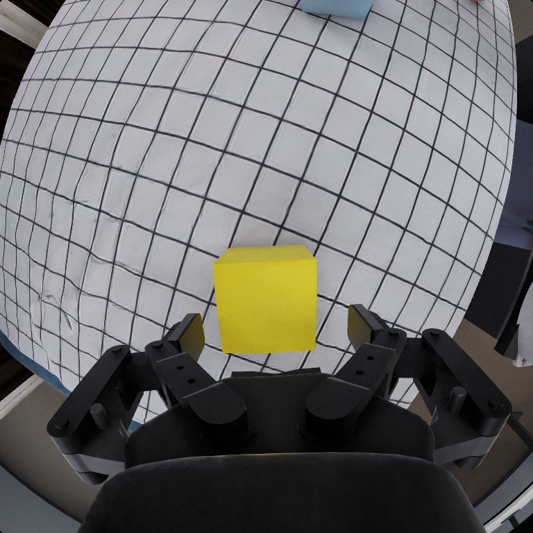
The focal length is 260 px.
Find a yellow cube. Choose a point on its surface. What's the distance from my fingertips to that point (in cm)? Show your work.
Where the fingertips would meet: pixel (275, 321), depth ≈ 15.1 cm
Yellow cube: pixel (284, 315), depth ≈ 17.9 cm
Forward = object depth − fingertip depth = 17.9 − 15.1 = 2.8 cm
Right of the fingertips ≈ 0.7 cm
Down from the fingertips ≈ 0.2 cm
Distance = √(forward² + right² + down²) = √(2.8² + 0.7² + 0.2²) = 2.9 cm
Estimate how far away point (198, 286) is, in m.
0.25
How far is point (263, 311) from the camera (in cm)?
17.9
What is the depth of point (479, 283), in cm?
32.8
